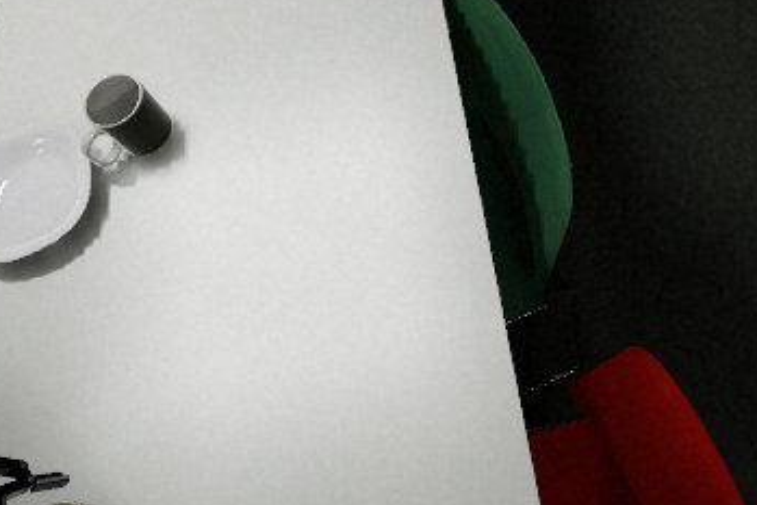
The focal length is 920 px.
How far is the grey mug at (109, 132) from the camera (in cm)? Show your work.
True size ≈ 12.4 cm
Opposite edges: (86, 156), (150, 93)
Size in pixels = √((150 - 86)² + (156 - 93)²) = 90 px
Distance from the camera = focal length × true size / size in pixels = 920 × 12.4 / 90 = 126.8 cm
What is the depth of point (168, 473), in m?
1.126
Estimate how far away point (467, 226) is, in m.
1.199
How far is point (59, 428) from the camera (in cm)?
117.9
